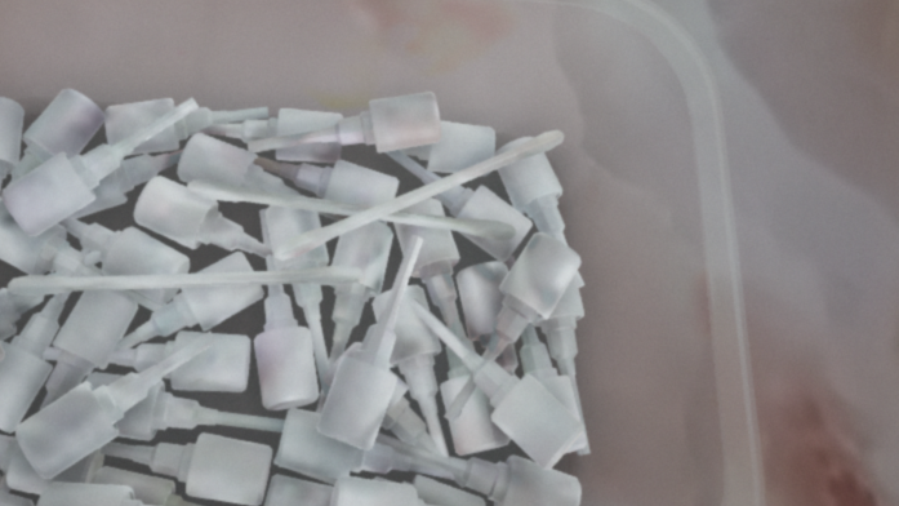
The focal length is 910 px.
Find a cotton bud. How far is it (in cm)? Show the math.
Position in the image: (395, 204)
Endpoints: (274, 255), (563, 133)
Span in the image = √((563 − 274)² + (255 − 133)²) = 314 px
True span ≈ 7.2 cm
Distance from the camera = focal length × true span / span in the image = 910 × 7.2 / 314 = 20.9 cm
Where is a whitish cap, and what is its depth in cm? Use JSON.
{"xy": [235, 467], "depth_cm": 17.8}
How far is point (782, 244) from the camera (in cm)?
22.5
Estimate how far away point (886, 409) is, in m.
0.211
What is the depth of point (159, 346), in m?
0.189
